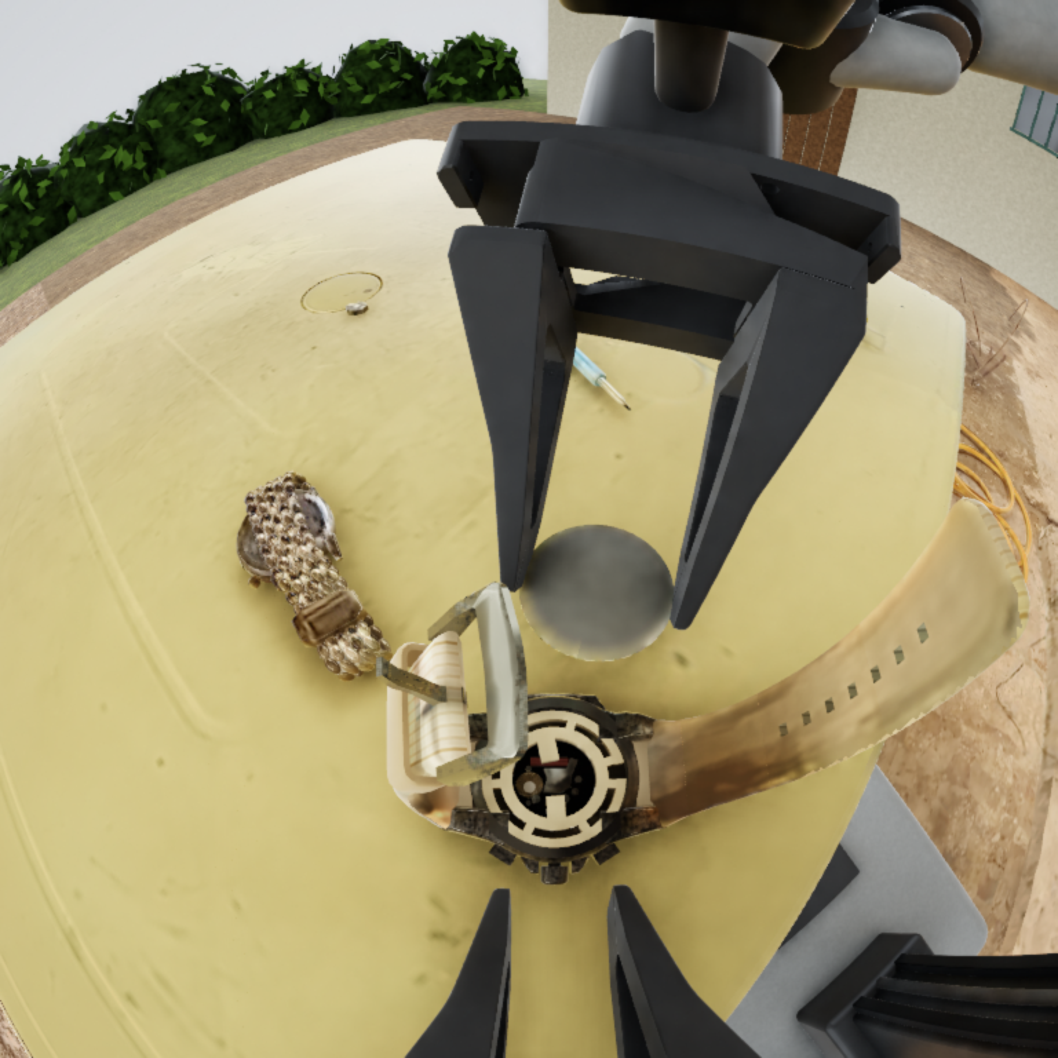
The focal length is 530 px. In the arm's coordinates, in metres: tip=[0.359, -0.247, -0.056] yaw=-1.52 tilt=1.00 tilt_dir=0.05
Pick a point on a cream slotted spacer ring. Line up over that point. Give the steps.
Cream slotted spacer ring: at (532, 823)
Spot straight below the gripper: (556, 895)
Gap right in the picture ≈ -0.006 m
Gap up in the picture ≈ 0.018 m
Picture right, in the arm's axes = (cos(yaw), sin(yaw)) = (cos(-1.52), sin(-1.52)) = (0.051, -0.999)
Picture up, in the arm's axes = (-sin(yaw), cos(yaw)) = (0.999, 0.051)
Move = gap right × picture right + gap up × picture up = -0.006 × (0.051, -0.999) + 0.018 × (0.999, 0.051) = (0.018, 0.007) m
Target = tip + move = (0.359, -0.247) + (0.018, 0.007) = (0.377, -0.240) m
Distance to move = √(0.018² + 0.007²) = 0.019 m
Lined up already (within 0.02 m)? 0.019 < 0.02, so yes
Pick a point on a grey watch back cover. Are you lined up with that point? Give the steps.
Grey watch back cover: at (624, 606)
Spot straight below the gripper: (556, 895)
Gap right in the picture ≈ 0.016 m
Gap up in the picture ≈ 0.067 m
Picture right, in the arm's axes = (cos(yaw), sin(yaw)) = (cos(-1.52), sin(-1.52)) = (0.051, -0.999)
Picture up, in the arm's axes = (-sin(yaw), cos(yaw)) = (0.999, 0.051)
Move = gap right × picture right + gap up × picture up = 0.016 × (0.051, -0.999) + 0.067 × (0.999, 0.051) = (0.068, -0.013) m
Target = tip + move = (0.359, -0.247) + (0.068, -0.013) = (0.427, -0.260) m
Distance to move = √(0.068² + (-0.013)²) = 0.069 m
Lined up (within 0.02 m)? 0.069 ≥ 0.02, so no
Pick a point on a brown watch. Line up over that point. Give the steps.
Brown watch: at (283, 555)
Spot straight below the gripper: (556, 895)
Gap right in the picture ≈ -0.084 m
Gap up in the picture ≈ 0.093 m
Picture right, in the arm's axes = (cos(yaw), sin(yaw)) = (cos(-1.52), sin(-1.52)) = (0.051, -0.999)
Picture up, in the arm's axes = (-sin(yaw), cos(yaw)) = (0.999, 0.051)
Move = gap right × picture right + gap up × picture up = -0.084 × (0.051, -0.999) + 0.093 × (0.999, 0.051) = (0.089, 0.089) m
Target = tip + move = (0.359, -0.247) + (0.089, 0.089) = (0.448, -0.158) m
Distance to move = √(0.089² + 0.089²) = 0.126 m
Lined up already (within 0.02 m)? 0.126 ≥ 0.02, so no
